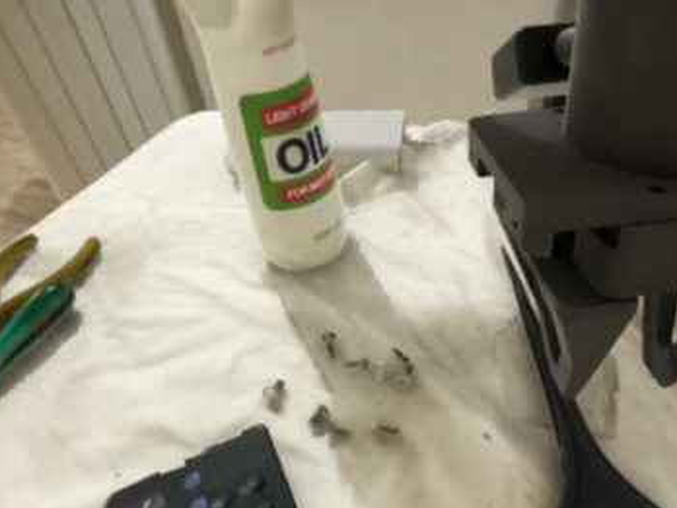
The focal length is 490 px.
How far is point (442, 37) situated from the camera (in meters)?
1.17

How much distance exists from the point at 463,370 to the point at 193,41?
1546 millimetres

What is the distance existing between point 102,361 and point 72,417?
0.03 m

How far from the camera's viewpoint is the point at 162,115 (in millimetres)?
1590

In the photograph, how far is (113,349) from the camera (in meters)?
0.30

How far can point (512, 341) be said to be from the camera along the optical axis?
26.7 cm

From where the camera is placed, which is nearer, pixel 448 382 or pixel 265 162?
pixel 448 382

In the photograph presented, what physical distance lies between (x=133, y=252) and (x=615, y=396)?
1.058ft

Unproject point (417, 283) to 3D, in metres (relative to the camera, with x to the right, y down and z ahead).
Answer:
(0.050, 0.018, 0.309)

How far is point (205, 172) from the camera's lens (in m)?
0.44

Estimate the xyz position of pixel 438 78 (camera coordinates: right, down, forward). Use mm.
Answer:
(262, -456, 1246)

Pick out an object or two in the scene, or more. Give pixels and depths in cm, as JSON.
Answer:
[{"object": "white bottle", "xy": [281, 172], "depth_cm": 27.9}, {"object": "green screwdriver", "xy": [51, 308], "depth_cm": 31.2}]

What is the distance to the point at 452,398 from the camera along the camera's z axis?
0.25 m

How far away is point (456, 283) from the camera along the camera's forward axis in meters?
0.30

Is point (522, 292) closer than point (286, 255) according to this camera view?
Yes

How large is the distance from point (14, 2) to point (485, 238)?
1457 mm

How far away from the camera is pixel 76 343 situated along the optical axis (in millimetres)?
311

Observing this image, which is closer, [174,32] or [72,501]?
[72,501]
